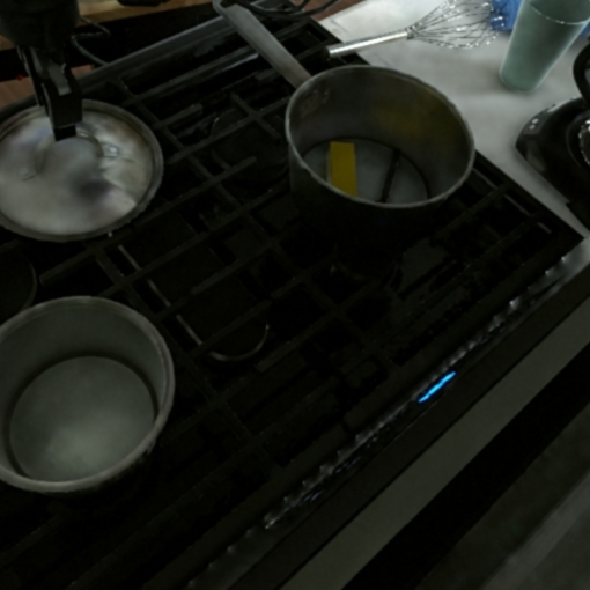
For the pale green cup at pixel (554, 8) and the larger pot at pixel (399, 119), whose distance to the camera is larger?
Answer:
The pale green cup.
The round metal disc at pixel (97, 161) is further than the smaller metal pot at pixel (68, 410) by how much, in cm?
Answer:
About 12 centimetres.
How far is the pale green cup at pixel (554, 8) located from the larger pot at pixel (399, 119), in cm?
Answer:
About 31 centimetres.
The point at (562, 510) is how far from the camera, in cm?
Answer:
About 63 centimetres.
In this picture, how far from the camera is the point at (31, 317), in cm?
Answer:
About 54 centimetres.
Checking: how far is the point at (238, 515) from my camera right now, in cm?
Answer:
About 56 centimetres.
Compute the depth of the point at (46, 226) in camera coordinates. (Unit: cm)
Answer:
About 67 centimetres.
